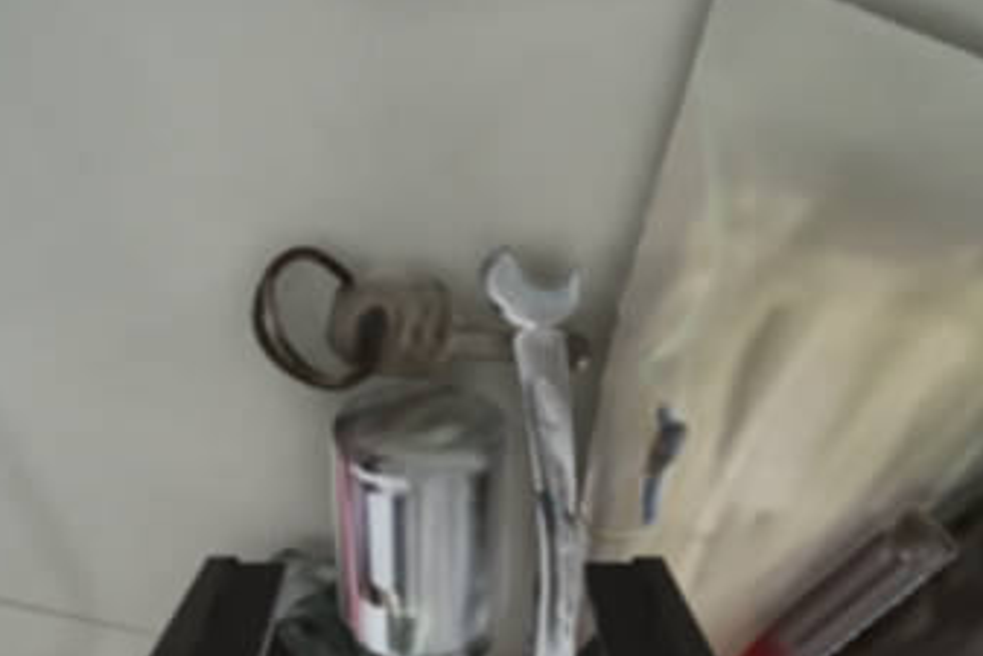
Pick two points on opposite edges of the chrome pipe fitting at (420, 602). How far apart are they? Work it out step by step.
Actual size ≈ 3.1 cm
Edges: (339, 602), (507, 602)
Size in the image = 507 - 339 = 168 px
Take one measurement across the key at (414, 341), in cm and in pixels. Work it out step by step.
Actual size ≈ 4.8 cm
Edges: (253, 304), (510, 364)
Size in the image = √((510 - 253)² + (364 - 304)²) = 264 px
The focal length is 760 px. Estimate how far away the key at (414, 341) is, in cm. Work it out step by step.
Distance from the camera = focal length · actual size / size in the image = 760 · 4.8 / 264 = 13.8 cm
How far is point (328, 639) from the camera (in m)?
0.149
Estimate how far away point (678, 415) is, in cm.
13.7
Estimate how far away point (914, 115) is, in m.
0.120
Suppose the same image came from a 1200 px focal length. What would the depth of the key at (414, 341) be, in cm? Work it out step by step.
Distance from the camera = focal length · actual size / size in the image = 1200 · 4.8 / 264 = 21.8 cm
